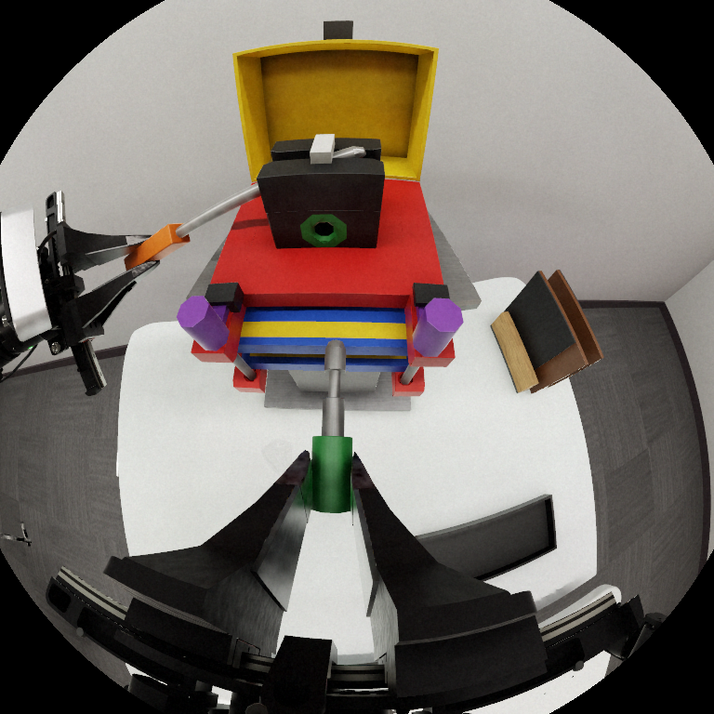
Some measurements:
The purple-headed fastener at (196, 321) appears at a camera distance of 105 millimetres.
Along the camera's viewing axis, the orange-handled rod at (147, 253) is 160 millimetres out.
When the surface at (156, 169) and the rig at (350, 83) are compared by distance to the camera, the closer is the rig at (350, 83).
